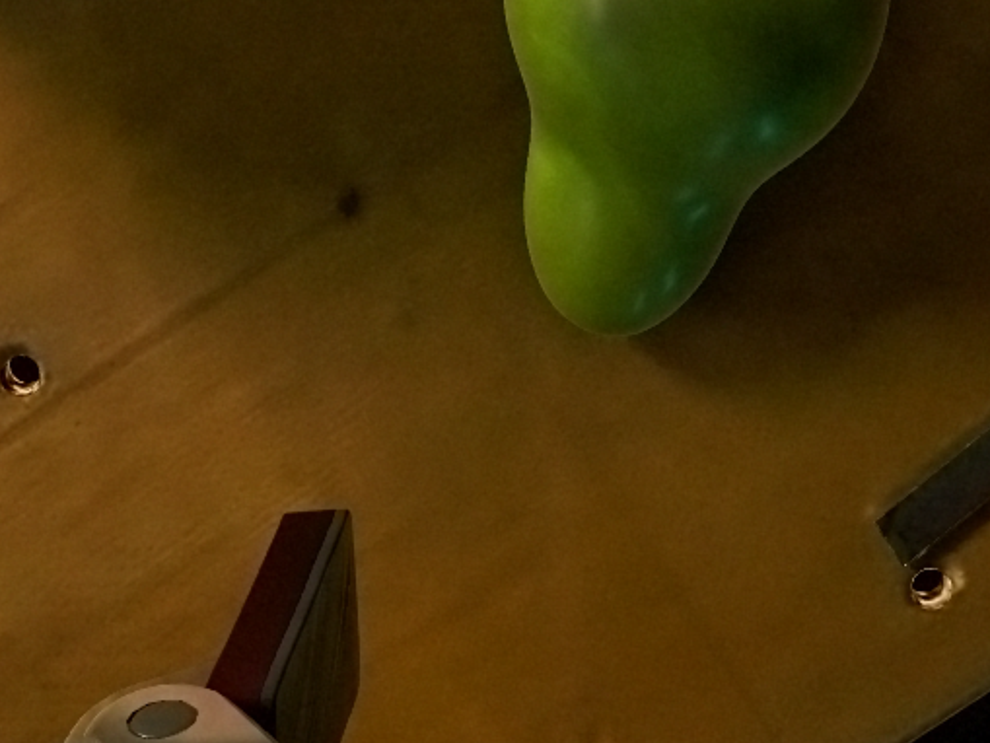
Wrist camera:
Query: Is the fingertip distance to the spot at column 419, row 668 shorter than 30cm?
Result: yep
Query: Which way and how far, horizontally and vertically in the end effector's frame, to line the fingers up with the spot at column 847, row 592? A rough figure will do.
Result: In the tool frame, pointing the fingers straight at the spot at column 847, row 592 calls for a shift of 3cm right and 7cm down.
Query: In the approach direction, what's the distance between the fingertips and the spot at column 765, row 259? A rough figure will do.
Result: In the pointing direction, the distance still to close between the jaws and the spot at column 765, row 259 is 13cm.
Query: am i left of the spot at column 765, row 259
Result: yep
